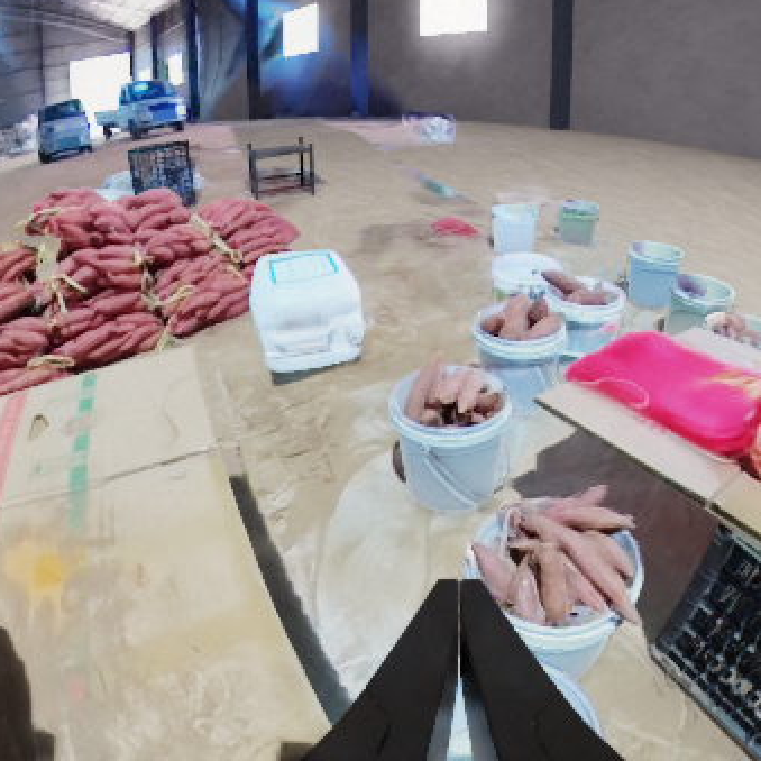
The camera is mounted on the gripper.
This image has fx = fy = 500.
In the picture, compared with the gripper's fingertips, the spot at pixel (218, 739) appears lower.
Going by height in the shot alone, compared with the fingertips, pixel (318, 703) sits lower.
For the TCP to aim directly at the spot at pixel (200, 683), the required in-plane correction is 194 mm left and 258 mm down.
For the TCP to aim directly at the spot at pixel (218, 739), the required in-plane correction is 167 mm left and 268 mm down.
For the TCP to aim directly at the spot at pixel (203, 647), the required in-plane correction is 202 mm left and 250 mm down.
